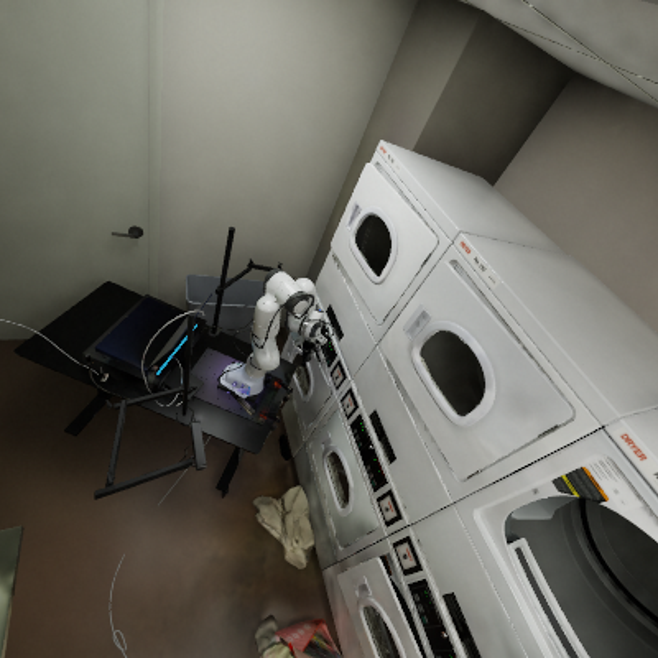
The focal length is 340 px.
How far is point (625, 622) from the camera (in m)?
1.15
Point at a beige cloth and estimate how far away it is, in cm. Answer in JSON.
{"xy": [296, 543], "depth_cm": 203.6}
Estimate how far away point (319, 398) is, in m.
2.02
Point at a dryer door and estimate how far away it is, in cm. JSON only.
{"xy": [461, 359], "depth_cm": 109.7}
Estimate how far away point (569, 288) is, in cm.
118.2
